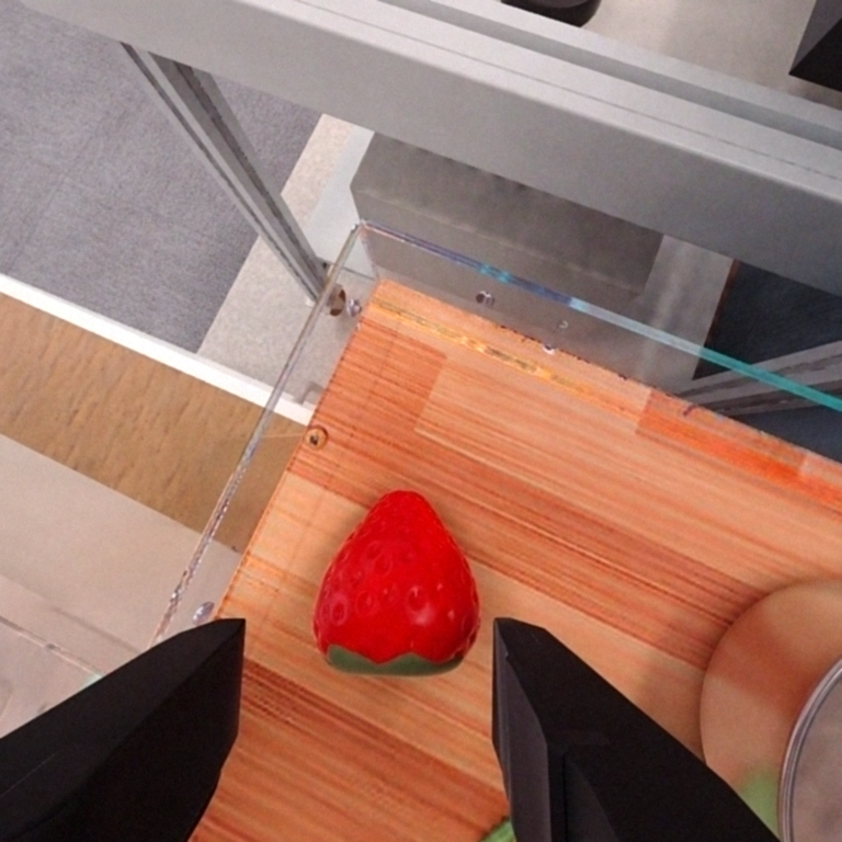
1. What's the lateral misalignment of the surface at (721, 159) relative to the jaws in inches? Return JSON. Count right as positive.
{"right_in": 5.2}
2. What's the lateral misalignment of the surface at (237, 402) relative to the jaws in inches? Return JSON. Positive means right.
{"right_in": -5.0}
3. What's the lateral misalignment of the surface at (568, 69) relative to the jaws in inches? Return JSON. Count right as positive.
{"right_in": 2.9}
